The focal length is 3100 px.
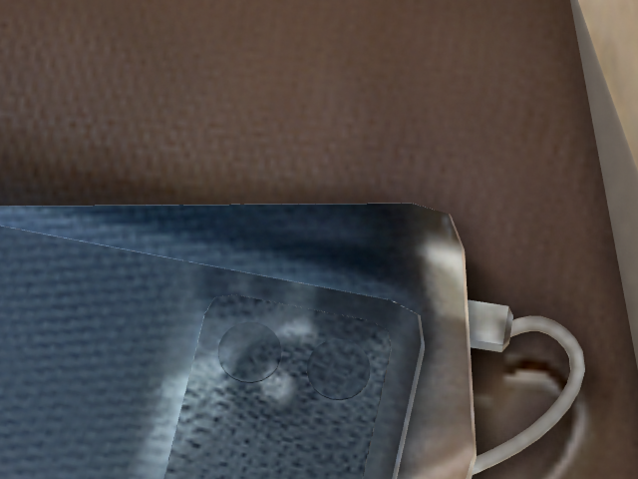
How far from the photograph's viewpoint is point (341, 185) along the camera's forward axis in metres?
0.632

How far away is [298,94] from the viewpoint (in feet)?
2.098

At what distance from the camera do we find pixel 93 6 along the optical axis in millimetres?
646

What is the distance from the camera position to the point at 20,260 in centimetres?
59.4

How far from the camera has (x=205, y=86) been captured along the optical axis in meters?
0.640

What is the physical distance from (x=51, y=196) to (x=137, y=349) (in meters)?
0.055

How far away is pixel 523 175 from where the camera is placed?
63.4 centimetres

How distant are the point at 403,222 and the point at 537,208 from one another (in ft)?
0.119

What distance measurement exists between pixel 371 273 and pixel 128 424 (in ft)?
0.191

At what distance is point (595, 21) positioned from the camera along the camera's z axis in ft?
1.112

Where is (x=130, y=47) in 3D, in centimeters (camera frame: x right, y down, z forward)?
(-3.9, -4.0, 64.2)

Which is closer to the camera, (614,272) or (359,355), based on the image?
(359,355)

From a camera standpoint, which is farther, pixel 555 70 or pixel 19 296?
pixel 555 70

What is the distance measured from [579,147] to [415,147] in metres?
0.034

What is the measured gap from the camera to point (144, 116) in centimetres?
63.7

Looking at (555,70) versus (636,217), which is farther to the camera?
(555,70)

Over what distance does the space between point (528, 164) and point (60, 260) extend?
0.103 m

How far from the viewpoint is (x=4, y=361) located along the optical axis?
587mm

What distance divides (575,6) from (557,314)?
0.064 m

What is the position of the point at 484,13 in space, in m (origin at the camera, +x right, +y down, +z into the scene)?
(0.035, -0.047, 0.647)

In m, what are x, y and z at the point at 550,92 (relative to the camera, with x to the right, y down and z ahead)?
(0.048, -0.030, 0.641)
